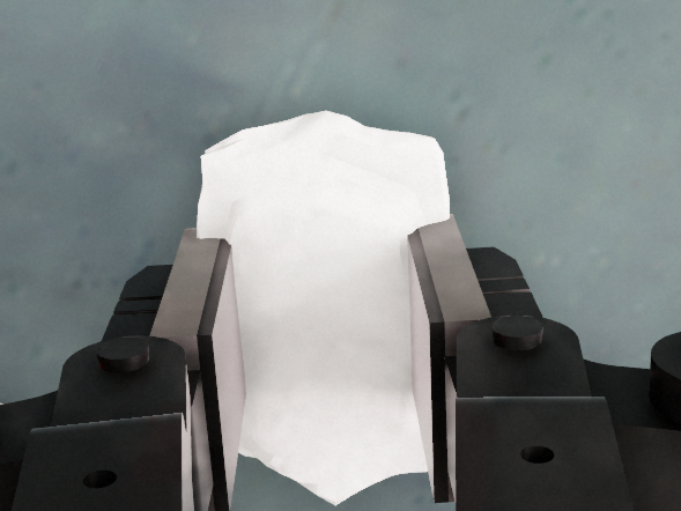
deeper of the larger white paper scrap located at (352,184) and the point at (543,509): larger white paper scrap located at (352,184)
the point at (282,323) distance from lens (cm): 15.4
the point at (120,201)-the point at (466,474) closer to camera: point at (466,474)
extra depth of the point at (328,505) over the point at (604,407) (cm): 11.9
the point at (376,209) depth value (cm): 14.9
